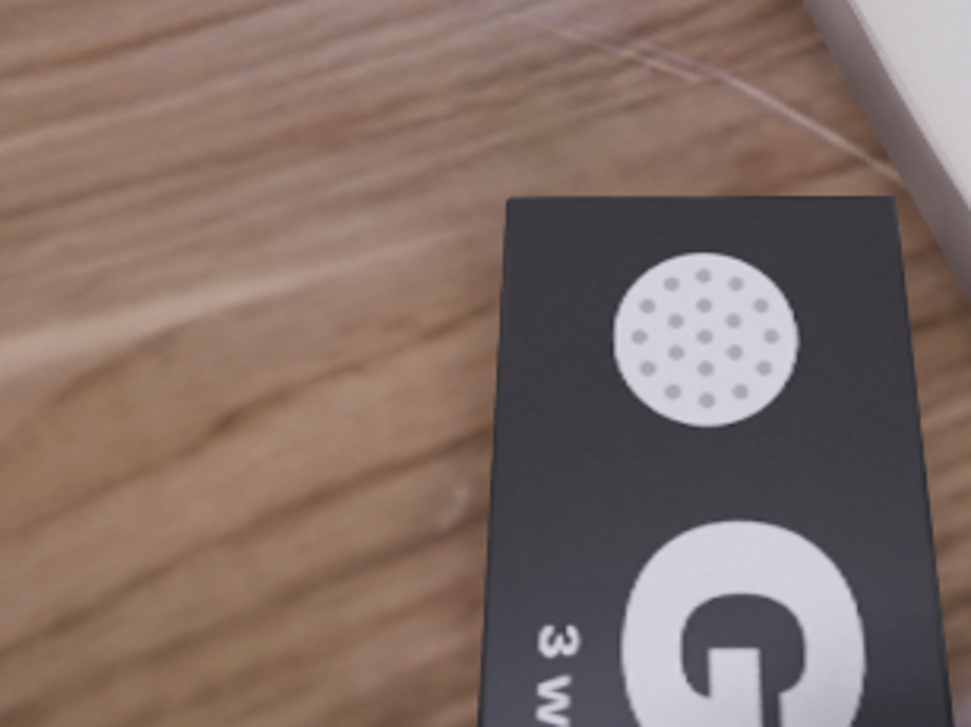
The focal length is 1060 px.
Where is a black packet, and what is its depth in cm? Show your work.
Position in the image: (808, 706)
Edge pixels: (484, 576), (939, 576)
Span in the image = 939 − 484 = 455 px
True span ≈ 4.1 cm
Depth = focal length × true span ÷ span in the image = 1060 × 4.1 ÷ 455 = 9.6 cm
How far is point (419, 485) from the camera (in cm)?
13.8
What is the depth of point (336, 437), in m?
0.140
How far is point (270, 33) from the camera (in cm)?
16.6
